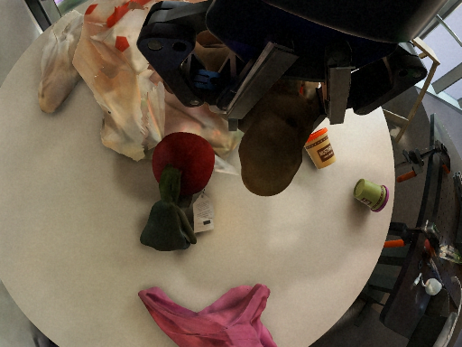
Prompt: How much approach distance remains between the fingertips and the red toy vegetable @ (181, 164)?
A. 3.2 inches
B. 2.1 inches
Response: B

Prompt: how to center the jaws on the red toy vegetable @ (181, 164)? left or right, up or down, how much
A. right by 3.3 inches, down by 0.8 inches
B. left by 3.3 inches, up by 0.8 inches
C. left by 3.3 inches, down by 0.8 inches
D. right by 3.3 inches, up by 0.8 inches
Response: C

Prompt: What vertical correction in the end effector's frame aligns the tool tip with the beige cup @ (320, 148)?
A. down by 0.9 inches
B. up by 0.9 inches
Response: B

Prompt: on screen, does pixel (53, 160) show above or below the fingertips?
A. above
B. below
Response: B

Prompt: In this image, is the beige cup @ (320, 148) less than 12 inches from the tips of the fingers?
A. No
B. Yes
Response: B

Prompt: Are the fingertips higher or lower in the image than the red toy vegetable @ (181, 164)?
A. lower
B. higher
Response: B

